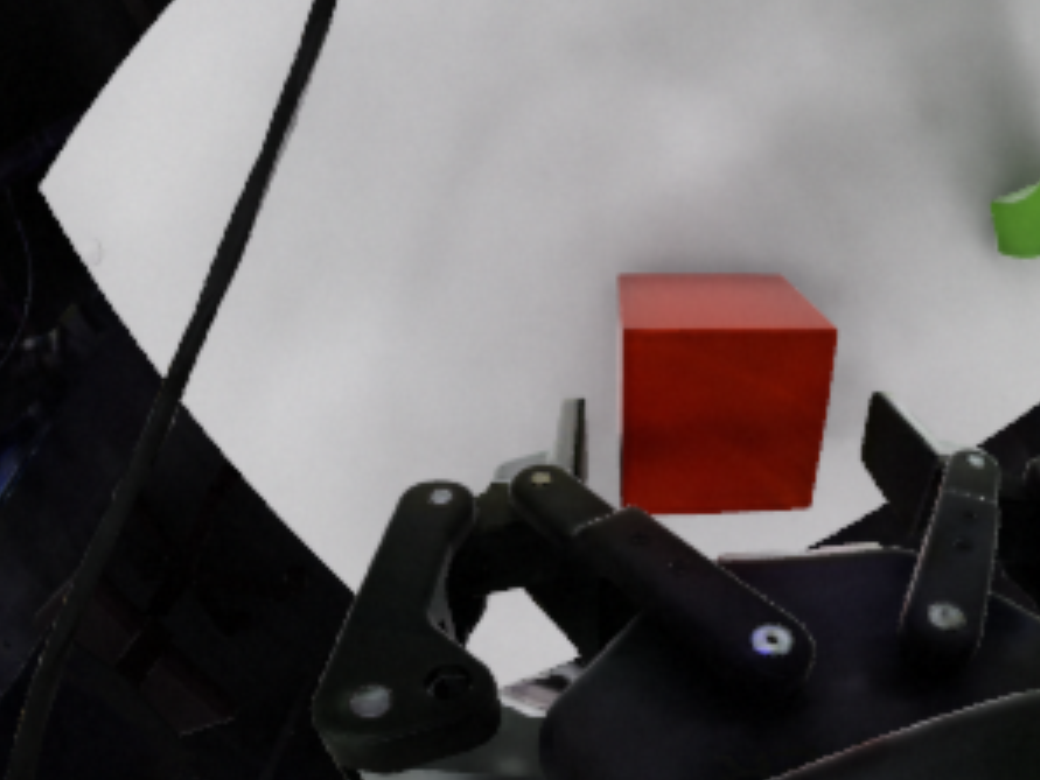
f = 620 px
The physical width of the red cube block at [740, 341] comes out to 5.1 cm.
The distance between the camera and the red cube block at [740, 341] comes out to 13.7 cm.
